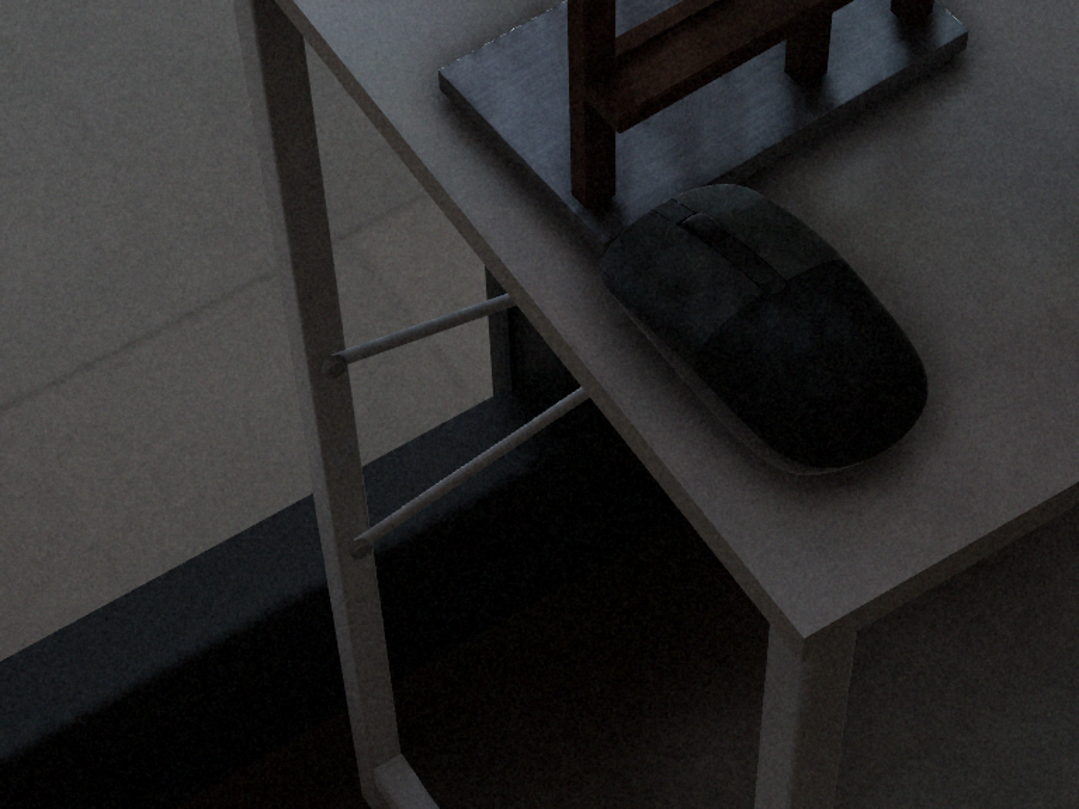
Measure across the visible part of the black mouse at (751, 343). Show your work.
Real size ≈ 6.1 cm
Endpoints: (694, 392), (847, 262)
Size in pixels = sqrt((847 - 694)^2 + (392 - 262)^2) = 201 px
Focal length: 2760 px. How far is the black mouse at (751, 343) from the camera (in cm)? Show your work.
Distance = focal length * real size / size in pixels = 2760 * 6.1 / 201 = 83.8 cm
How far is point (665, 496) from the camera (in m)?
1.679
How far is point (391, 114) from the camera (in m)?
0.931
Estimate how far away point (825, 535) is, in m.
0.829
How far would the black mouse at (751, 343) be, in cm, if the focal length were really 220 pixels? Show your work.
Distance = focal length * real size / size in pixels = 220 * 6.1 / 201 = 6.7 cm
